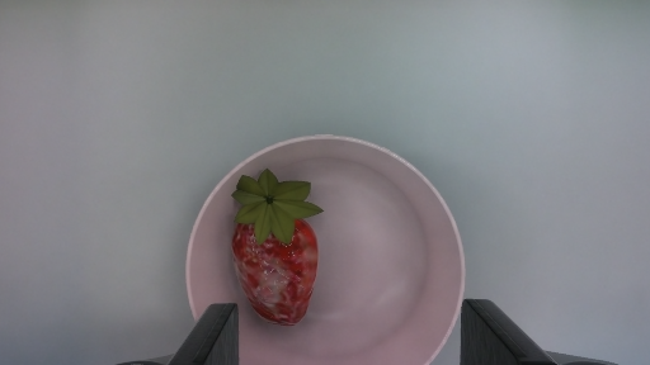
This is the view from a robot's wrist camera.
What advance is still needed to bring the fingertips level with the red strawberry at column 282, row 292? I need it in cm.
13.3 centimetres
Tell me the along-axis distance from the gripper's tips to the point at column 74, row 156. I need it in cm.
16.5 centimetres
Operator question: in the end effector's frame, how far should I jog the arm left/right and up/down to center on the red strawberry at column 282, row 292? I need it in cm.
Left by 2.5 centimetres, down by 2.5 centimetres
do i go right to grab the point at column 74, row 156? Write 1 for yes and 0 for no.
0
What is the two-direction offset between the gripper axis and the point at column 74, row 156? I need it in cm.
Left by 13.2 centimetres, up by 3.6 centimetres
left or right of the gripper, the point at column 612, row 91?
Right
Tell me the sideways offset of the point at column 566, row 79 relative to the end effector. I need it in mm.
Right by 113 millimetres
